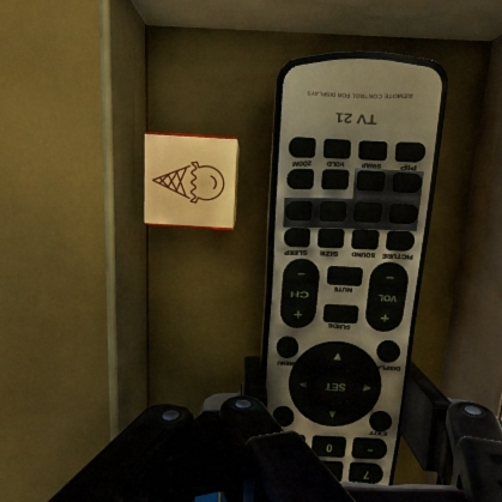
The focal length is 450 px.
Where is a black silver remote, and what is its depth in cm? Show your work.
Position in the image: (370, 131)
Edges: (266, 254), (422, 274)
Span in the image = sqrt((422 - 266)^2 + (274 - 254)^2) = 157 px
Real span ≈ 4.9 cm
Depth = focal length * real span / span in the image = 450 * 4.9 / 157 = 14.0 cm
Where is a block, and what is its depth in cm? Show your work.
Position in the image: (206, 200)
Edges: (143, 178), (237, 183)
Span in the image = sqrt((237 - 143)^2 + (183 - 178)^2) = 94 px
Real span ≈ 2.8 cm
Depth = focal length * real span / span in the image = 450 * 2.8 / 94 = 13.4 cm
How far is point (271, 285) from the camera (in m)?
0.143
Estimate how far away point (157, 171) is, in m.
0.136
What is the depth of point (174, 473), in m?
0.111
